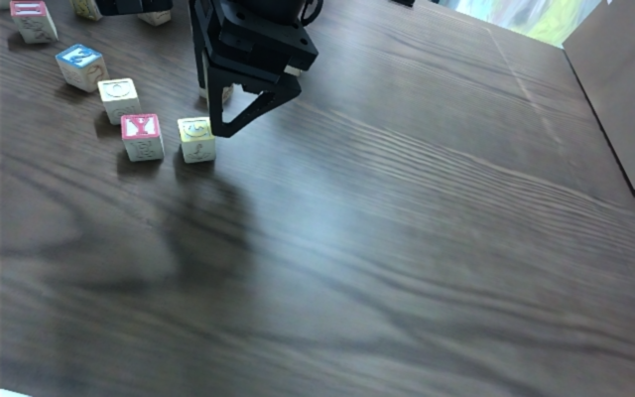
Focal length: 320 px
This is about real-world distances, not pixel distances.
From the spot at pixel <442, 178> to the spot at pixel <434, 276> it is 134 mm.
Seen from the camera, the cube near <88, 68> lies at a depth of 324 mm.
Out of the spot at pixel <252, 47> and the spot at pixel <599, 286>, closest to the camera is the spot at pixel <252, 47>.
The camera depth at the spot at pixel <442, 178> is 389 mm.
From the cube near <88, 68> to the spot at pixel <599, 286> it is 585 mm.
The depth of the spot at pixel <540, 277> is 338 mm.
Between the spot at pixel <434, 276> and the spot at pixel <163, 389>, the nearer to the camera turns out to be the spot at pixel <163, 389>.
